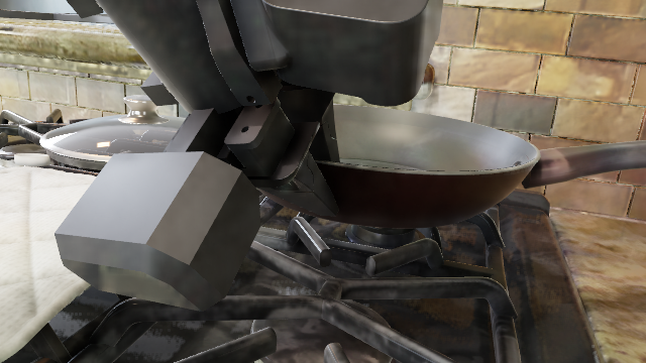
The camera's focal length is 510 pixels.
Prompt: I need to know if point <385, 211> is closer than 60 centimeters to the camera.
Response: yes

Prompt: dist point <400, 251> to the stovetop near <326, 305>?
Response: 8.8 centimeters

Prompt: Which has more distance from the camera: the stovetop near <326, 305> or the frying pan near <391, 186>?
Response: the stovetop

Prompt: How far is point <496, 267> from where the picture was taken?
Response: 38.5 centimeters

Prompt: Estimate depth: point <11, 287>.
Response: 23.8 centimeters

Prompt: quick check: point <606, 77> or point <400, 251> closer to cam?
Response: point <400, 251>

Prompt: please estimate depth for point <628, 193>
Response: 62.3 centimeters

